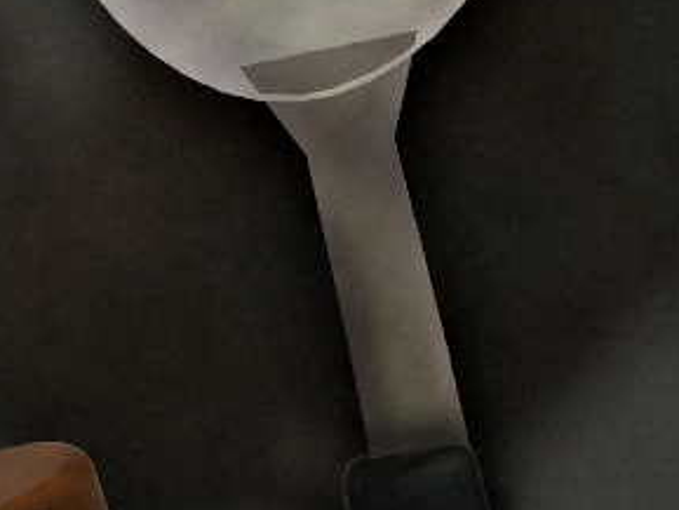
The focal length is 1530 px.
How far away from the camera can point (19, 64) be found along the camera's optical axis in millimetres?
134

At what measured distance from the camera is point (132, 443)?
144 millimetres

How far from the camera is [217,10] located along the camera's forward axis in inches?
4.91

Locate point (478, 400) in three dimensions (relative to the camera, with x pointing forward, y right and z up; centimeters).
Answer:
(14.2, 1.3, -1.4)

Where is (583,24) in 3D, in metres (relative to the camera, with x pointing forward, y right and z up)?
(0.132, 0.021, 0.020)

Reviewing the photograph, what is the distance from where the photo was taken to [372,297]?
12.4 centimetres

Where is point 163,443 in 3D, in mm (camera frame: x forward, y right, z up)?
(144, -17, -18)

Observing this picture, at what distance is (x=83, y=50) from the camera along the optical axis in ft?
0.437

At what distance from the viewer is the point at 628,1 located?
5.15 inches

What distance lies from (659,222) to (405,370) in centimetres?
2.9

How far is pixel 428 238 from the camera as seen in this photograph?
0.138 meters

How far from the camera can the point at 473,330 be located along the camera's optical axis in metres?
0.140

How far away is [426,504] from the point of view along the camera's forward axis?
0.398 feet
